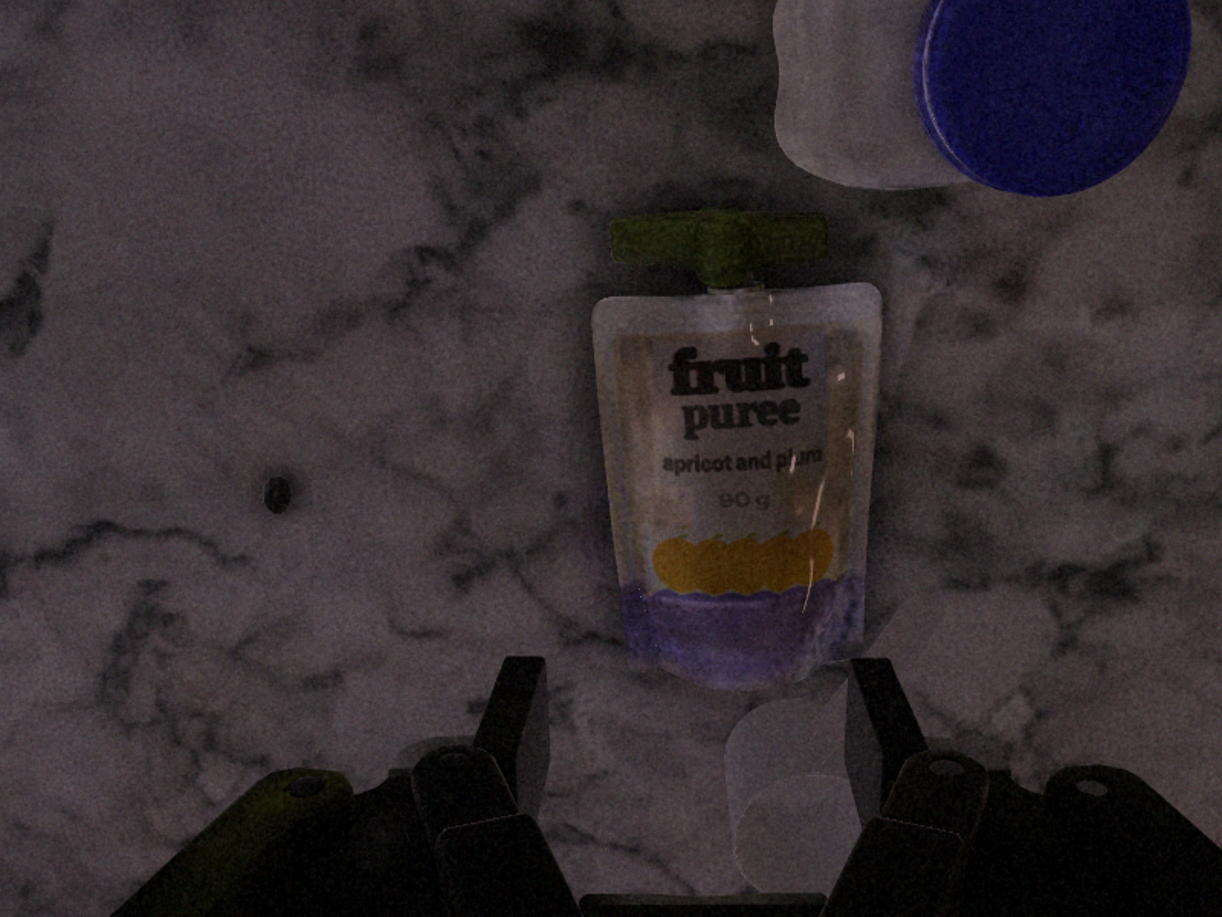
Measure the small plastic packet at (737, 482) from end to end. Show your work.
Real span ~ 11.3 cm
Endpoints: (737, 284), (737, 690)
Span in pixels = 690 - 284 = 406 px
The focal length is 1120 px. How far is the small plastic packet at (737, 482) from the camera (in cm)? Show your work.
Distance = focal length * real span / span in pixels = 1120 * 11.3 / 406 = 31.2 cm
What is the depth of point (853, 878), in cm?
12.4
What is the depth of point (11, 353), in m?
0.314
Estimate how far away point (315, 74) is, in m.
0.288
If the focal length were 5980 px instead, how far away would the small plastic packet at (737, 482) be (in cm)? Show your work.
Distance = focal length * real span / span in pixels = 5980 * 11.3 / 406 = 166.4 cm
